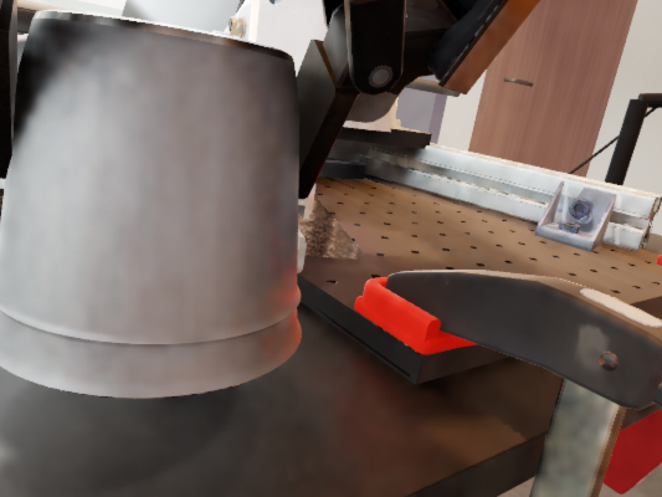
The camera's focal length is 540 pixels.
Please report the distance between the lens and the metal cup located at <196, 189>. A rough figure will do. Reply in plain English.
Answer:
It's about 4 inches away.
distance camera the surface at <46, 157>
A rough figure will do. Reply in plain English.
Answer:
Looks like 4 inches.
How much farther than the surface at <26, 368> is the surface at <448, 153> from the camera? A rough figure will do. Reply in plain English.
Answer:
Roughly 14 inches farther from the camera.
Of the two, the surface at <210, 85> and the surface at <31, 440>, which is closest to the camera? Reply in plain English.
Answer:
I'd say the surface at <210, 85>.
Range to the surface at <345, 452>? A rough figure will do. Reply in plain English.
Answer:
The surface at <345, 452> sits about 5 inches away.
